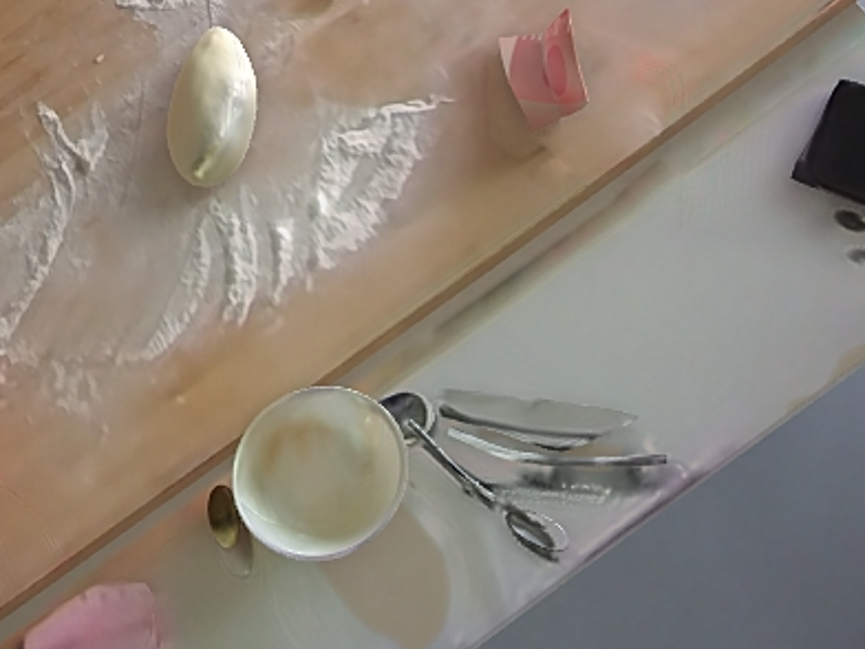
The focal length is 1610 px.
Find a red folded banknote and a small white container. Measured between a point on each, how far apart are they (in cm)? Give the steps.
Red folded banknote: pixel (528, 76), depth ≈ 107.8 cm
Small white container: pixel (305, 442), depth ≈ 105.4 cm
Offset across the image ≈ 28.5 cm
Depth offset = 107.8 - 105.4 = 2.4 cm
Distance = sqrt(offset across the image^2 + depth offset^2) = sqrt(28.5^2 + 2.4^2) = 28.6 cm
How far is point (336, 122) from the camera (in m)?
1.08
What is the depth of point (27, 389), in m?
1.05
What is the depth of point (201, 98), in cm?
105.2
